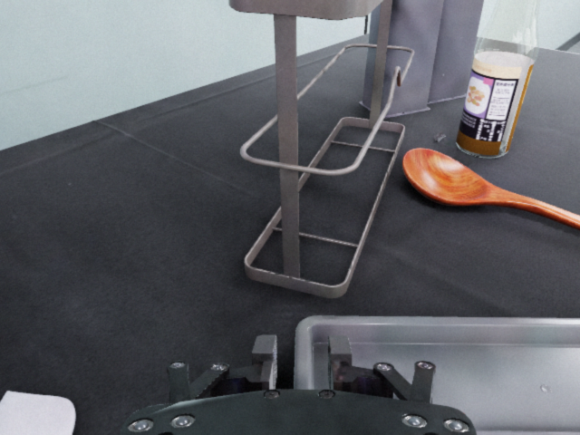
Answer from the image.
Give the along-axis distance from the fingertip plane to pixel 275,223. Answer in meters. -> 0.136 m
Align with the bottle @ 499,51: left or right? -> Right
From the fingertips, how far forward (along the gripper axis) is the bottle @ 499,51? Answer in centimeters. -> 18.6 cm
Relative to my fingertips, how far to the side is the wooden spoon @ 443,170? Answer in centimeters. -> Right: 11.3 cm
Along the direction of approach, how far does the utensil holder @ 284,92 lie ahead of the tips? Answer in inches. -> 1.2 in
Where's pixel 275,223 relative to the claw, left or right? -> Left
